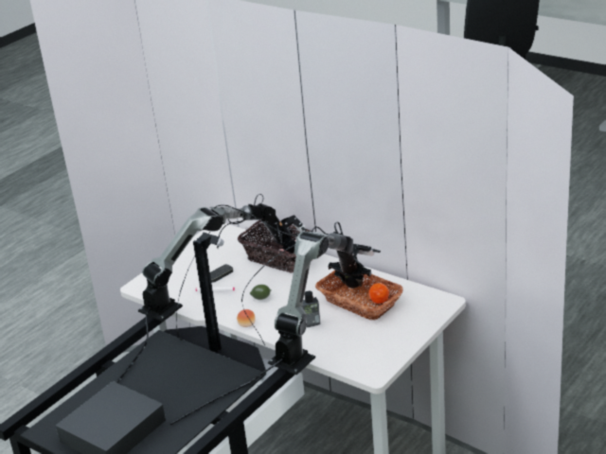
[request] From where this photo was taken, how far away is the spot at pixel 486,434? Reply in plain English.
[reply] It's roughly 4.33 m from the lens.
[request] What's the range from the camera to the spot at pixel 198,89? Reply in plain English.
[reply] The depth is 4.39 m.
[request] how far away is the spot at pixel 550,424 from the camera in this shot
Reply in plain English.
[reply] Roughly 3.79 m from the viewpoint.
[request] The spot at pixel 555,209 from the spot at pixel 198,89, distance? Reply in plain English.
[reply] 1.65 m or so.
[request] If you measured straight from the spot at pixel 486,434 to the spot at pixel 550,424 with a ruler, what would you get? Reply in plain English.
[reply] The distance is about 0.57 m.
